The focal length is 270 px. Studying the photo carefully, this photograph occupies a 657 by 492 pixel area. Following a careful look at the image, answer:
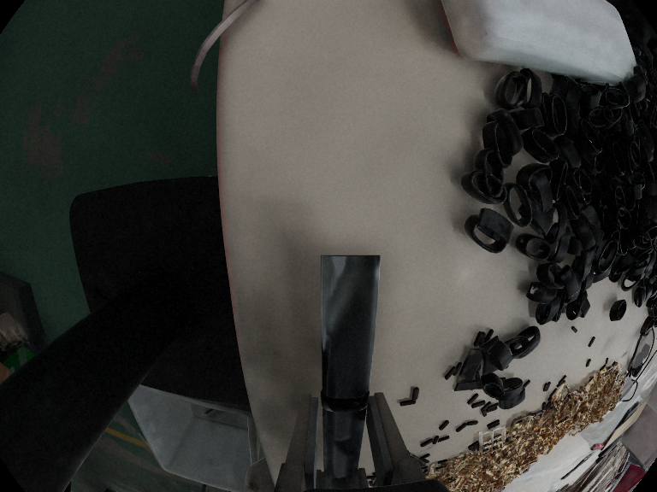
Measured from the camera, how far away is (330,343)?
4.01 inches

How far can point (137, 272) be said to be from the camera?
1.669 feet

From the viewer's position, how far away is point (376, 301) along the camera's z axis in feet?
0.320

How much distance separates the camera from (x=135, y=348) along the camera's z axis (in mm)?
344

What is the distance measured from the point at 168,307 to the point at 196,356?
0.171 meters

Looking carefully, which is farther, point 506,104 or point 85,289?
point 85,289

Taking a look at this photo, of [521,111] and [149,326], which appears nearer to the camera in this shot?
[521,111]

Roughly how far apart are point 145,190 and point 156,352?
32.5 centimetres

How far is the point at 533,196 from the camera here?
108mm

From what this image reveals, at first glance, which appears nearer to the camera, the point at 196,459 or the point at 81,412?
the point at 81,412

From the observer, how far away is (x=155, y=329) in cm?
41.0

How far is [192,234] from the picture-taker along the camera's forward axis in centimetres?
48.7

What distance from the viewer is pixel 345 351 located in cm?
10.3

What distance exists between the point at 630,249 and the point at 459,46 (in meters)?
0.170

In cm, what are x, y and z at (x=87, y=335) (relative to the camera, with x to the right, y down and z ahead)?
(-36.7, 13.6, 27.8)

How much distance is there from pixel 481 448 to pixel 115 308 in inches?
21.51

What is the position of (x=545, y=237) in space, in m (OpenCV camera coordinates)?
(0.118, -0.005, 0.113)
